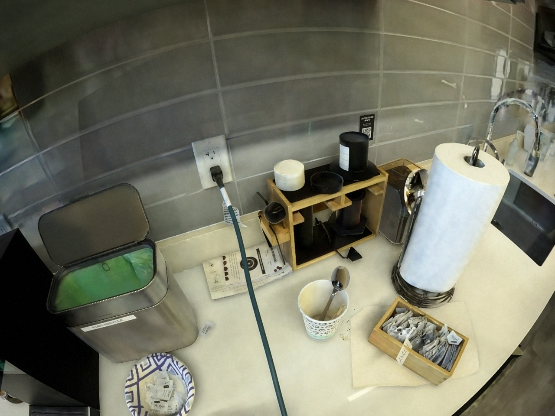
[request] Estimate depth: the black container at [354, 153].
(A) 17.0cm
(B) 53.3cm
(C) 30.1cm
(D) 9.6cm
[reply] B
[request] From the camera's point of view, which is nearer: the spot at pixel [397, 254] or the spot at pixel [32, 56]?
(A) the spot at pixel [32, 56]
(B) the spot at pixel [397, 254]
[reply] A
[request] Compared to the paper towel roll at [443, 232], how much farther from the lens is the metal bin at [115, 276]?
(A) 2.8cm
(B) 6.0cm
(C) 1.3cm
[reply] B
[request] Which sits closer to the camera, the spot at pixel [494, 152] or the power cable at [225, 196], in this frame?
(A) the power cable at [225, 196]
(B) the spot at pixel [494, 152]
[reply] A
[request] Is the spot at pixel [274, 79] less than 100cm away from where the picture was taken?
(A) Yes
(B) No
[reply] A
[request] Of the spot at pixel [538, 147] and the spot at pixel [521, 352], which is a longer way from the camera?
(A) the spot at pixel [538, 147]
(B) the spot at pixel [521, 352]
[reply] A
